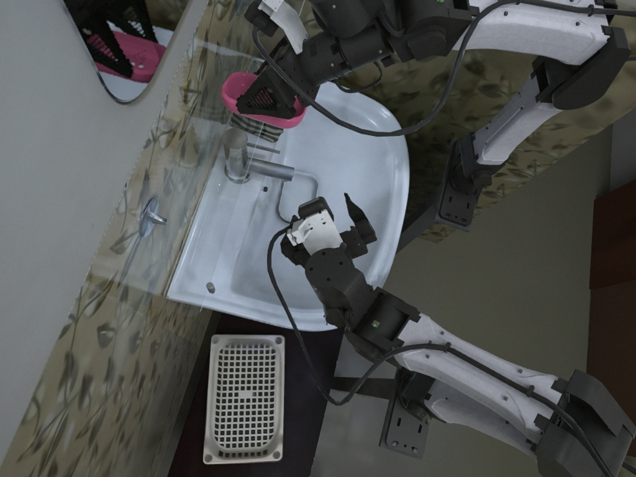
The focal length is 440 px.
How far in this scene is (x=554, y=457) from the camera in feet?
1.312

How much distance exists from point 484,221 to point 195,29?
1.557 metres

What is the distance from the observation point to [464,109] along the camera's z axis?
99.7 cm

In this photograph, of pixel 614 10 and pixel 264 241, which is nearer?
pixel 614 10

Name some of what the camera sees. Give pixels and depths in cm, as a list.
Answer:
- cream plastic grid basket [236,390]: 103.4 cm

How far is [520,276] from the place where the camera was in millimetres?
1792

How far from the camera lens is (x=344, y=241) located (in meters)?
0.648

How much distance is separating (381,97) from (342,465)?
1.197 meters

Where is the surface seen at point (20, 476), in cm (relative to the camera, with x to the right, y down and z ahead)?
(-29.7, 23.7, 43.6)

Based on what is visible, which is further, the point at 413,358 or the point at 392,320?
the point at 392,320

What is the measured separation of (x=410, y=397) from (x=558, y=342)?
1334 mm

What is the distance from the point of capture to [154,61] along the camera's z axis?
0.460 meters

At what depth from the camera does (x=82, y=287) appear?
45.1 cm

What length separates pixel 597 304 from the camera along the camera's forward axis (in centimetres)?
175.5

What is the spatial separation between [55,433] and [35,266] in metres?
0.252

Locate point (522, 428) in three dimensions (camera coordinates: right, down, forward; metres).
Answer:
(0.208, 0.194, 0.446)

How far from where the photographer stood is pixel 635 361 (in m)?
1.507

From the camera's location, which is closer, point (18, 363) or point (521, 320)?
point (18, 363)
